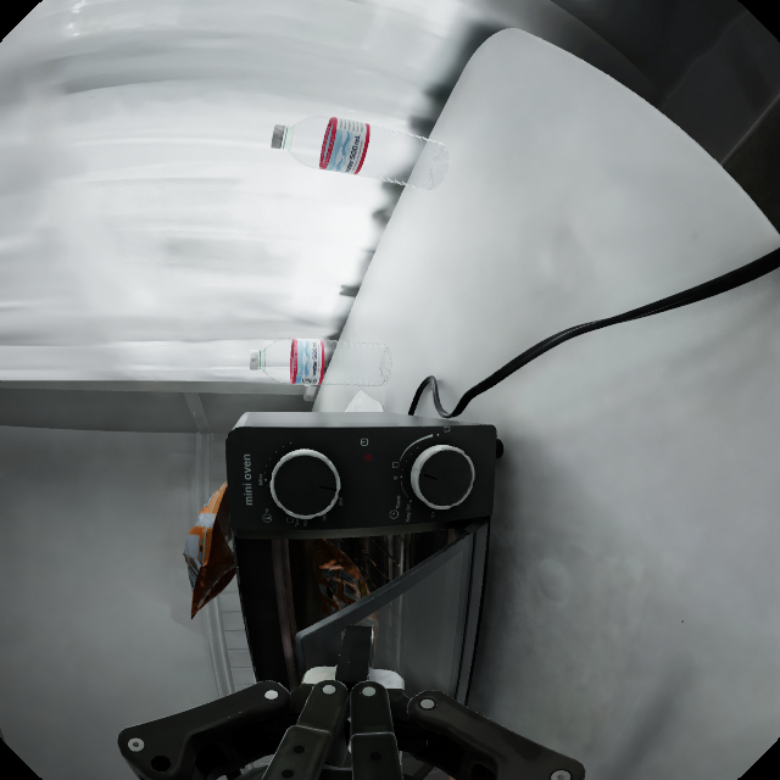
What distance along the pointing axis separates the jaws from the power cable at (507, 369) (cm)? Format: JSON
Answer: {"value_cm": 7.7}
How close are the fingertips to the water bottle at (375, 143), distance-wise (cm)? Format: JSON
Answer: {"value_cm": 40.4}
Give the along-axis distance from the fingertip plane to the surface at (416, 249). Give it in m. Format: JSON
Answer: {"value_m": 0.297}
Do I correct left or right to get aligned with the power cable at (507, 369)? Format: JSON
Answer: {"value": "right"}
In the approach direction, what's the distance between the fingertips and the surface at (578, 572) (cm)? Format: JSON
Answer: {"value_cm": 6.1}
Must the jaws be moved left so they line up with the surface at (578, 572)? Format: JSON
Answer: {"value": false}
